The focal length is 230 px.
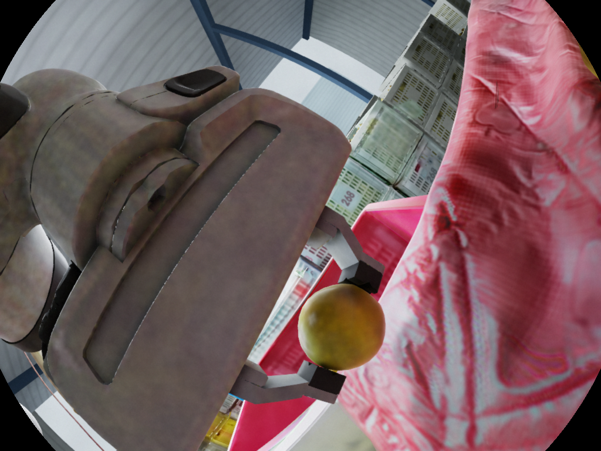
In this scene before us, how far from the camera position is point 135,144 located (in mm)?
64

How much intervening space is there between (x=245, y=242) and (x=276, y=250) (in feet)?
0.041

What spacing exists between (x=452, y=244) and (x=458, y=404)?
0.090 meters

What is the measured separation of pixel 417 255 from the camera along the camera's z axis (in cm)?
13.6

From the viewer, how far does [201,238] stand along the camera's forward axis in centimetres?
8.1

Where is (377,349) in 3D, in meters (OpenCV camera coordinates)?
(0.034, 0.054, 0.087)

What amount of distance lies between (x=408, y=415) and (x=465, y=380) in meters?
0.039

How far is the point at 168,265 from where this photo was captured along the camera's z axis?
0.246 feet

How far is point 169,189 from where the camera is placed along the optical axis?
7.8 cm

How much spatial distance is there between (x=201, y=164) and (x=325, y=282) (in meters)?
0.448

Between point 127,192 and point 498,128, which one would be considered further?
point 498,128

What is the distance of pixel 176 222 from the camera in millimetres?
82

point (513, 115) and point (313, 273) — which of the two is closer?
point (513, 115)

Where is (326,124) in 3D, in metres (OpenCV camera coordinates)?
(0.015, -0.059, 0.125)

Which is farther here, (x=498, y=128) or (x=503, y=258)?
(x=498, y=128)

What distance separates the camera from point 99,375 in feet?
0.158

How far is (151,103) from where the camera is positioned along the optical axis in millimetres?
72
